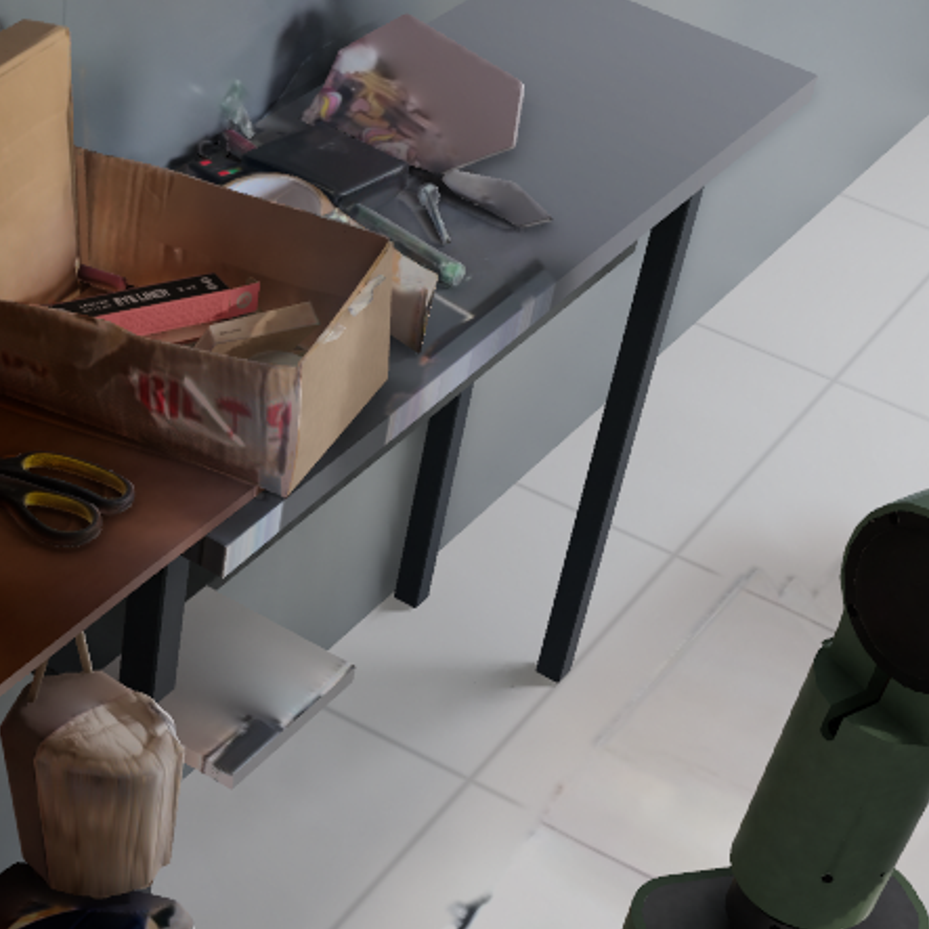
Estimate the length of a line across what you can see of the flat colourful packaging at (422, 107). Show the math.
Actual size ≈ 14.9 cm
Endpoints: (335, 55), (499, 153)
Size in the image = √((499 - 335)² + (153 - 55)²) = 191 px
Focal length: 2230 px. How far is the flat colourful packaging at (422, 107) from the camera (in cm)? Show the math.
Distance from the camera = focal length · actual size / size in the image = 2230 · 14.9 / 191 = 174.0 cm
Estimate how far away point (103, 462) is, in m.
1.372
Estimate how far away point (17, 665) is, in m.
1.225
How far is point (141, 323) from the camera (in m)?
1.391
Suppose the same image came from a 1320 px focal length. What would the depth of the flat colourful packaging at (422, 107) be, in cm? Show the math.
Distance from the camera = focal length · actual size / size in the image = 1320 · 14.9 / 191 = 103.0 cm
